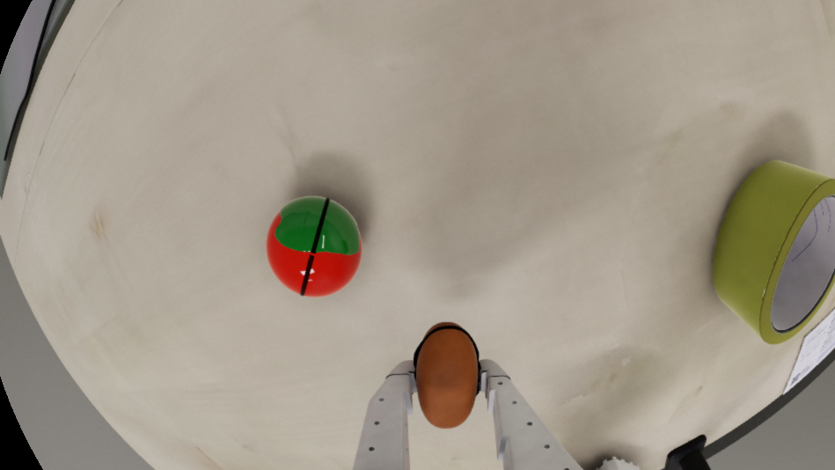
| the yellow green tape roll left/right of gripper | Right |
| Camera frame vertical offset sign from the gripper's centerline for the yellow green tape roll | Up |
| TCP approach offset of the yellow green tape roll | 2.4 centimeters |
